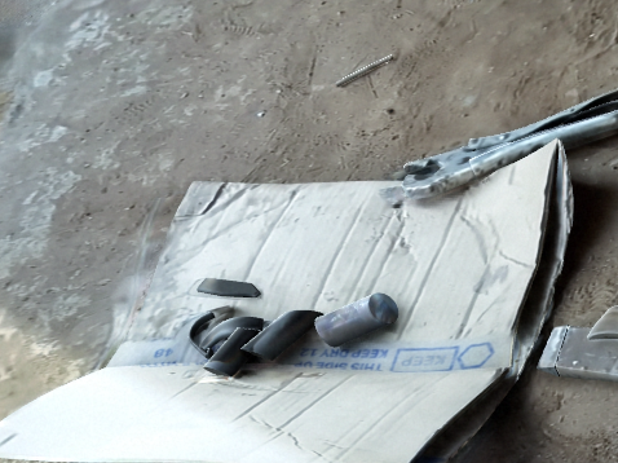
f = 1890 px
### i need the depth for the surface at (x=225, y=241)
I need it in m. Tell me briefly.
About 1.68 m from the camera.

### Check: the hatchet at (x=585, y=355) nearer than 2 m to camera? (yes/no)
Yes

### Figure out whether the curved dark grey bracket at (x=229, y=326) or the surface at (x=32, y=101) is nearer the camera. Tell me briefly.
That would be the curved dark grey bracket at (x=229, y=326).

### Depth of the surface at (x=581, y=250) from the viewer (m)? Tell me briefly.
Around 1.51 m.

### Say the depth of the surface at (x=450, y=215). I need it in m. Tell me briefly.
Depth: 1.60 m.

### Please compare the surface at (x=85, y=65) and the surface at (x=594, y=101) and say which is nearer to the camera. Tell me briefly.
The surface at (x=594, y=101) sits closer.

